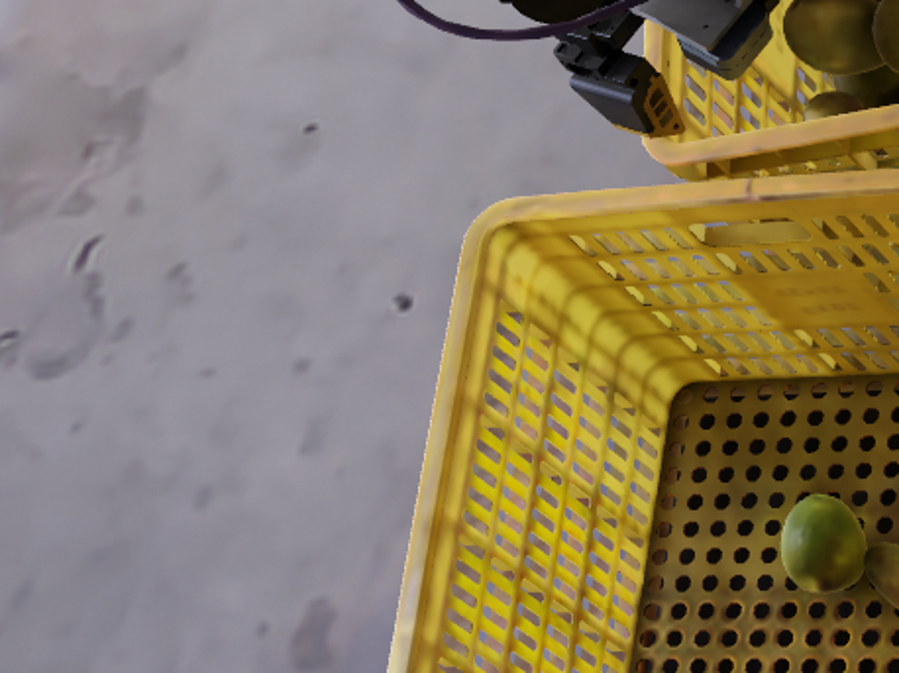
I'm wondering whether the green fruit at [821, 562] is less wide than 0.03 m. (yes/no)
no
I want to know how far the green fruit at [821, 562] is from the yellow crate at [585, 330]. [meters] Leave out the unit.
0.21
